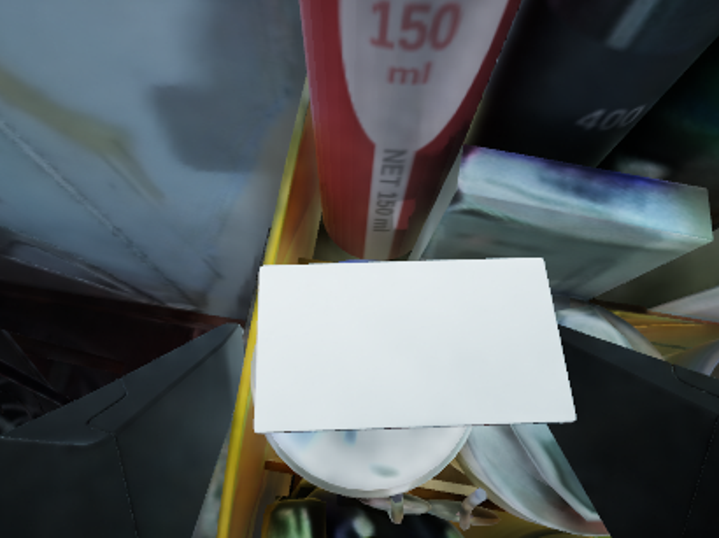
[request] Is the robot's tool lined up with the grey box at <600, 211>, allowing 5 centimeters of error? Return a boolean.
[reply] False
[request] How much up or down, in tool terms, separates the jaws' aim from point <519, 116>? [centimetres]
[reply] 5.4 centimeters up.
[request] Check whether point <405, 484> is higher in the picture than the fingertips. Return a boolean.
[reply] False.
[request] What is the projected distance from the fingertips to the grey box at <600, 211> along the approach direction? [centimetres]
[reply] 3.0 centimeters.
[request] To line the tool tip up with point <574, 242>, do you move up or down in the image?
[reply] Up.
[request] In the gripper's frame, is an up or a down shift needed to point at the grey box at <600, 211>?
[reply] Up.
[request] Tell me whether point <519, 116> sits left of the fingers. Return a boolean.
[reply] False
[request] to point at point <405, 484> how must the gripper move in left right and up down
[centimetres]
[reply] 1.2 centimeters to the right, then 6.0 centimeters down.
